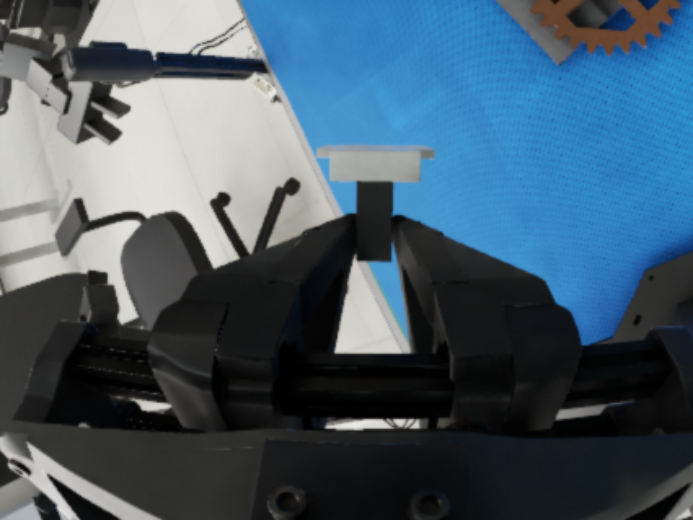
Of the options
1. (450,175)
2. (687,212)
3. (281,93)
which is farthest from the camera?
(281,93)

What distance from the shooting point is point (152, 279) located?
1311 millimetres

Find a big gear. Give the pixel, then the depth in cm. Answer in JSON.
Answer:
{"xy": [633, 4], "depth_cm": 26.3}

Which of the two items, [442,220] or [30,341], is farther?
[30,341]

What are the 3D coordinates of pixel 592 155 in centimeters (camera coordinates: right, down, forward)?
(20.6, -8.5, 34.2)

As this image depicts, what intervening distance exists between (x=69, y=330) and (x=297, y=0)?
1.582ft

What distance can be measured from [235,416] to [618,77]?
375mm

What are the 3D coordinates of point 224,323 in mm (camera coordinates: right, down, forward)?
(-24, 13, 88)

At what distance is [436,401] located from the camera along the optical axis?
91 millimetres

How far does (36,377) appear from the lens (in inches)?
3.33

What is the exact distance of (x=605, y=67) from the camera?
1.027 feet

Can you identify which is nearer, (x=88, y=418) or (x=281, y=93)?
(x=88, y=418)

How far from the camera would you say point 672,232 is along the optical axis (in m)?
0.32

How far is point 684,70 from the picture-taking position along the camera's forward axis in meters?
0.28

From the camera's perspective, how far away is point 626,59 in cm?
30.0

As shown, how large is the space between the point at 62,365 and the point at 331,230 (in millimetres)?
85

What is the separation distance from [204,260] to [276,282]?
1.15 meters

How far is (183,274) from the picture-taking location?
3.925ft
